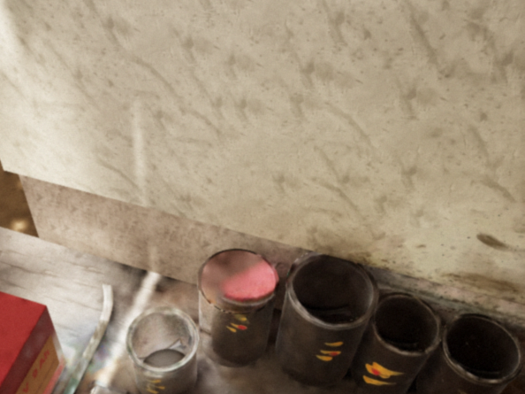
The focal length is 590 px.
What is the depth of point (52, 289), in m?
1.03
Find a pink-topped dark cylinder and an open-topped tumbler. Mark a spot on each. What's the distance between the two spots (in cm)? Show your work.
Pink-topped dark cylinder: pixel (232, 287), depth ≈ 82.1 cm
Open-topped tumbler: pixel (175, 328), depth ≈ 90.0 cm
Offset in the image plane ≈ 10.8 cm
Depth offset = 90.0 - 82.1 = 7.9 cm
Distance = √(offset in the image plane² + depth offset²) = √(10.8² + 7.9²) = 13.4 cm
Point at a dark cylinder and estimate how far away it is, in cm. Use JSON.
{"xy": [330, 310], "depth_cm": 93.8}
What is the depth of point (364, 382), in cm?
88.8
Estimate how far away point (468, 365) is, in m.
0.91
